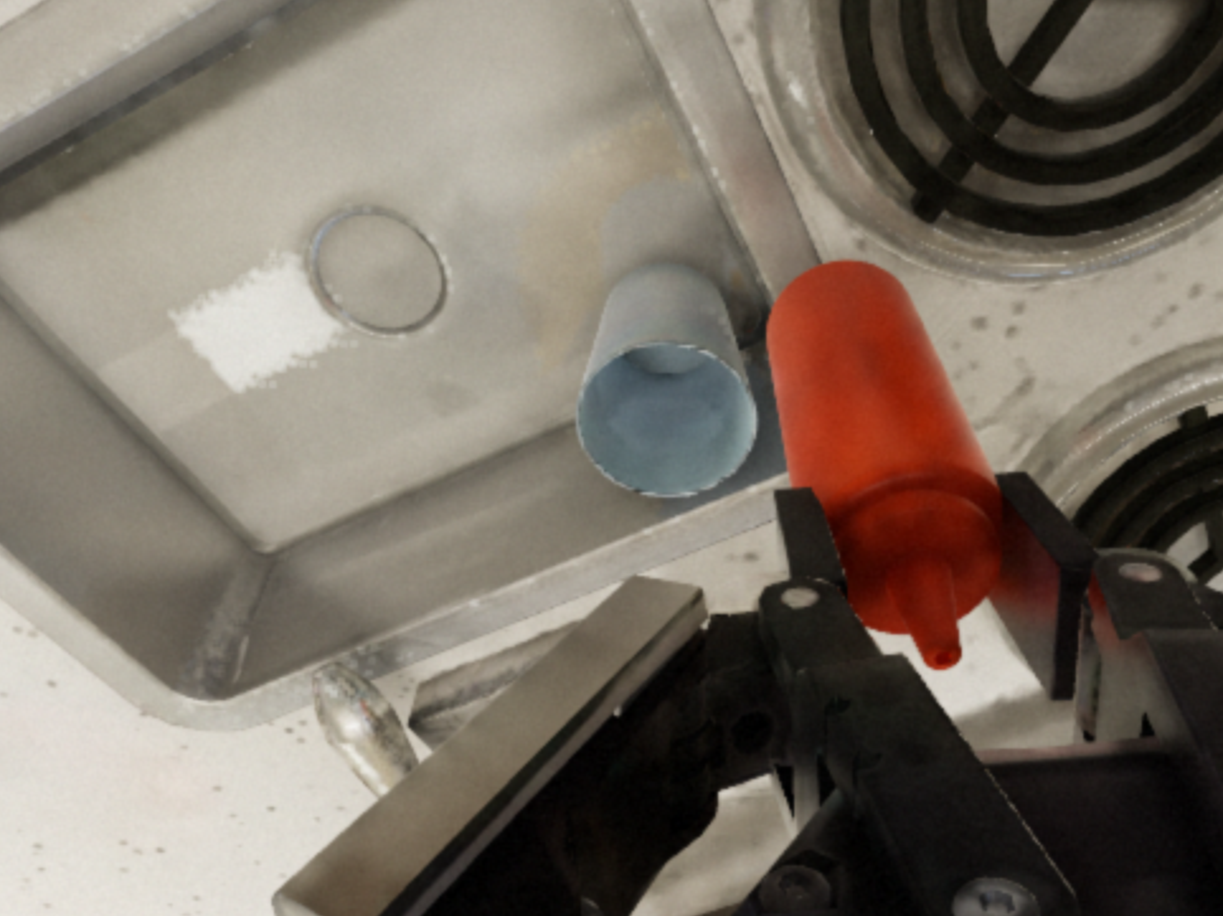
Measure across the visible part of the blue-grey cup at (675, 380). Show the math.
Actual span ≈ 4.3 cm
Edges: (583, 380), (748, 380)
Apparent span = 748 - 583 = 165 px
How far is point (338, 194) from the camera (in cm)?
29.5
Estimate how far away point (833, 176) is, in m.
0.223
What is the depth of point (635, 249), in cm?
31.0
